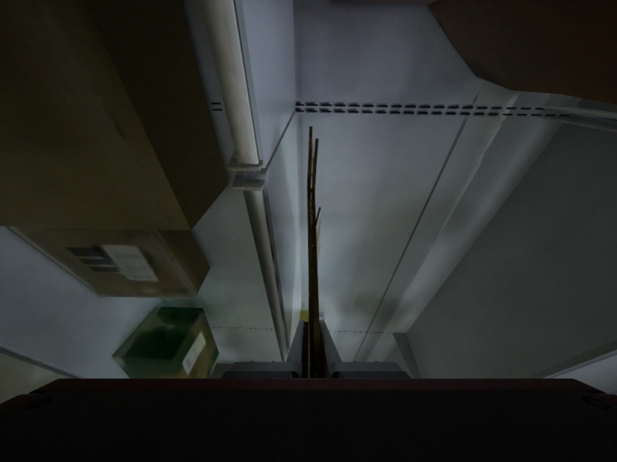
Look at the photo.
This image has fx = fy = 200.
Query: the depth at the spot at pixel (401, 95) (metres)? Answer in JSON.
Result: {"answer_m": 0.338}
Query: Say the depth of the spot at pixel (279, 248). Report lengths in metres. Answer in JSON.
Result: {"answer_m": 0.209}
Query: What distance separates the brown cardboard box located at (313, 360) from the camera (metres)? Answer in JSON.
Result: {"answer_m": 0.101}
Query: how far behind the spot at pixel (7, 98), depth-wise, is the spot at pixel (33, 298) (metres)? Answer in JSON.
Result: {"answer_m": 0.224}
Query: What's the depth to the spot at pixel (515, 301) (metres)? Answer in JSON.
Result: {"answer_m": 0.433}
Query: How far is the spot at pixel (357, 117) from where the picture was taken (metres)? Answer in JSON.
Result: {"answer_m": 0.360}
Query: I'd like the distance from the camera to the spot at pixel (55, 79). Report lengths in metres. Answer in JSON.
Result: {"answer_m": 0.191}
